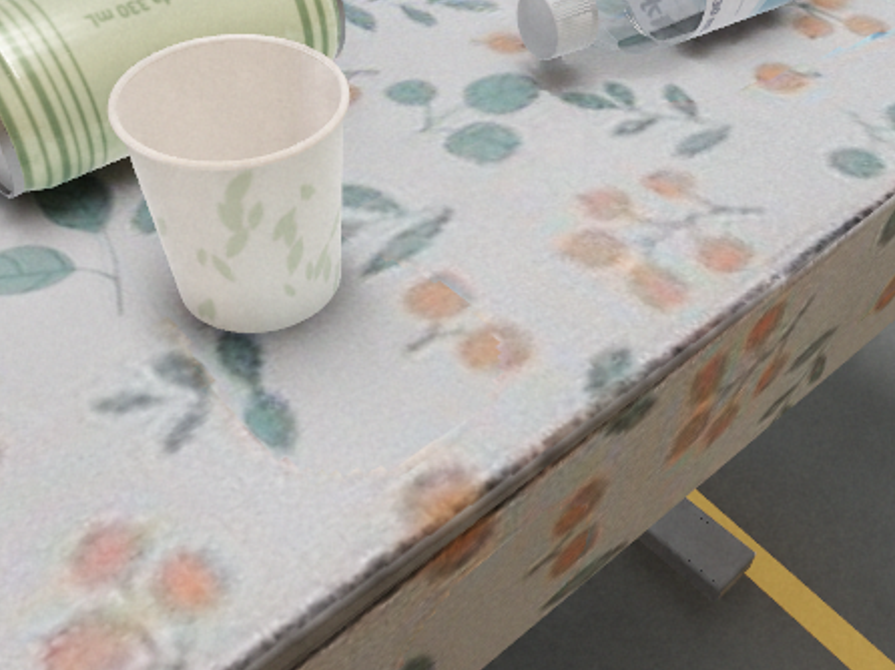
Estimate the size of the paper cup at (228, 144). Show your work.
True span ≈ 9.5 cm
Opposite edges: (228, 34), (228, 330)
Span in pixels = 330 - 34 = 296 px
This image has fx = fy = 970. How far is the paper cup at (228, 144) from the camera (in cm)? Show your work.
Depth = focal length * true span / span in pixels = 970 * 9.5 / 296 = 31.1 cm
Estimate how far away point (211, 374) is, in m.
0.31
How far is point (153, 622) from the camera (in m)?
0.25
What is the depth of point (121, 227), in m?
0.35
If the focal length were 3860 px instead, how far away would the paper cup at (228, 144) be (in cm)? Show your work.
Depth = focal length * true span / span in pixels = 3860 * 9.5 / 296 = 123.9 cm
